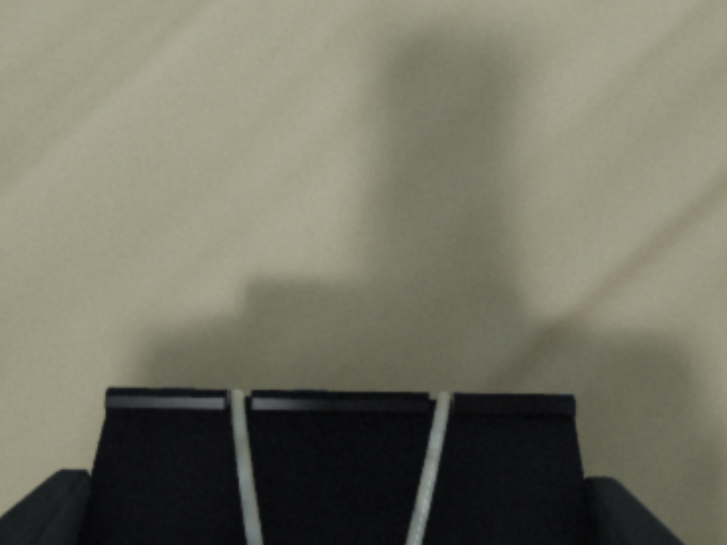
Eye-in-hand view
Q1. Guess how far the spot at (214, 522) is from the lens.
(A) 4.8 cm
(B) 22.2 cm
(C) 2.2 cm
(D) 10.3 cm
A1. D

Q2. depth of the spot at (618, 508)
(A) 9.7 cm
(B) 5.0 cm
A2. A

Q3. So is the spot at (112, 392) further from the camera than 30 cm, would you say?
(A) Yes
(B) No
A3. B

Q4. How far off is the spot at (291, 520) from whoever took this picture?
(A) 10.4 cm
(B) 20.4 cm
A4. A

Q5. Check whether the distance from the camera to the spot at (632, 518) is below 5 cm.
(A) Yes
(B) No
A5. B

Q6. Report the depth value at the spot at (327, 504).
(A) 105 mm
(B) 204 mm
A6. A

